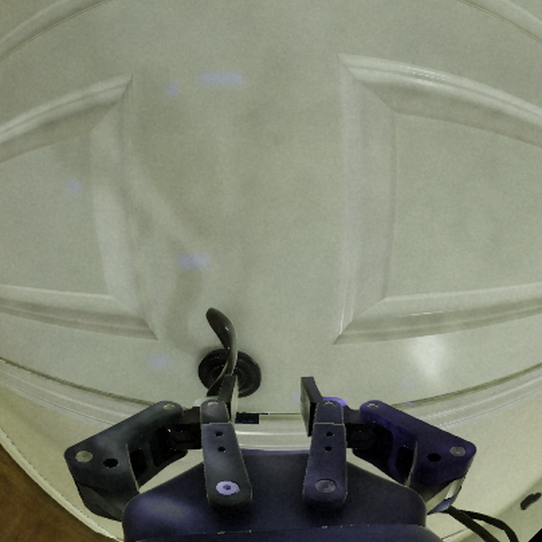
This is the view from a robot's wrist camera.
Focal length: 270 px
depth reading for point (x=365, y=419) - 4.1 inches.
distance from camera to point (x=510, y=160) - 7.1 inches.
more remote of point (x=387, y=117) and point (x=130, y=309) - Point (x=130, y=309).
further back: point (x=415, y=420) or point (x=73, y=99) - Point (x=73, y=99).
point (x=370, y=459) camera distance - 3.8 inches.
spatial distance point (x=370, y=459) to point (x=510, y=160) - 11.3 inches.
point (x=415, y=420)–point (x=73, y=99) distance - 13.7 inches.
